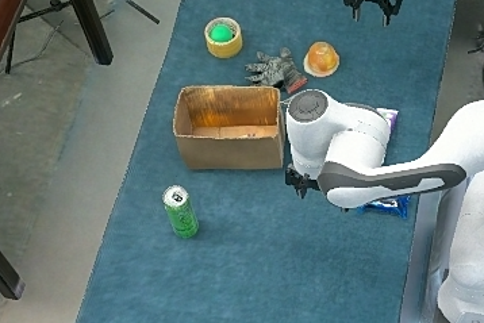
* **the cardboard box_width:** 0.26 metres
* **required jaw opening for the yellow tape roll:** 0.09 metres
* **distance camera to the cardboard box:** 2.31 metres
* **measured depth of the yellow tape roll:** 2.42 metres
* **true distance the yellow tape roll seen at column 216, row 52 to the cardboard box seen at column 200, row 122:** 0.23 metres
